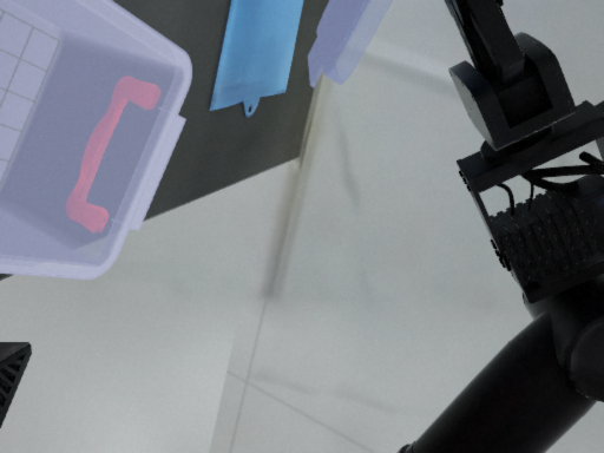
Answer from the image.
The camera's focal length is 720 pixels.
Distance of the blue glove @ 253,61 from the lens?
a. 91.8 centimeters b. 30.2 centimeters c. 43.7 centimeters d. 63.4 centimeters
d
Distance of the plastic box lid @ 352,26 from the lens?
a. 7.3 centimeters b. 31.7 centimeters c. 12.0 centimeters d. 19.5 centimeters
b
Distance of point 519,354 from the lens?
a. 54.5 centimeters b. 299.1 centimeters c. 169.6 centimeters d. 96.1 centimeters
a
